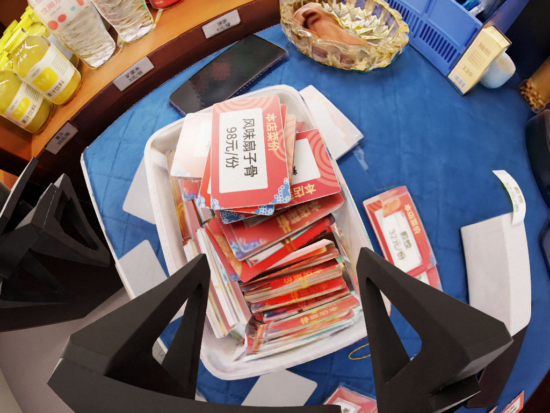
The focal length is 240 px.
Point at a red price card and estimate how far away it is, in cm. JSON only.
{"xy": [250, 131], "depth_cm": 17.1}
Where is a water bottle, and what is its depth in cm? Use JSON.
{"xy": [71, 29], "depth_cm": 17.4}
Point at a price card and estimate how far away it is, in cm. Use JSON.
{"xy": [389, 226], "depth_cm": 23.3}
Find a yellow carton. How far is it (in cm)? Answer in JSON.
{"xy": [472, 59], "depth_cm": 21.7}
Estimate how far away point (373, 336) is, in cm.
8.8
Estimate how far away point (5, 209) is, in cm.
7.3
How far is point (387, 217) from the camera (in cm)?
23.5
